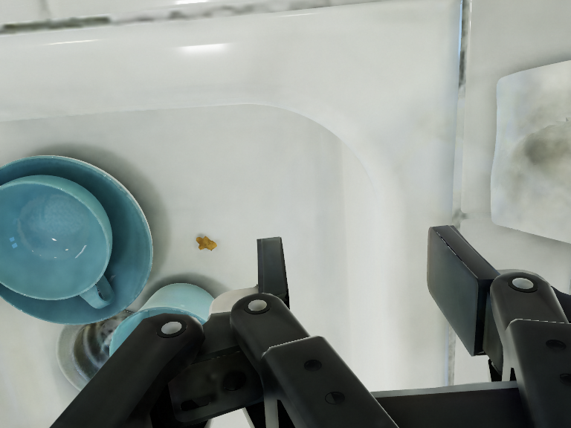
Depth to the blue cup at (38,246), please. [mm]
Roughly 459 mm from the viewpoint.
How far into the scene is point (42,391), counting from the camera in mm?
I'd say 535 mm.
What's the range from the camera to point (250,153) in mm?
Estimated at 441 mm.
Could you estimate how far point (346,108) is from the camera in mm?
I'd say 228 mm.
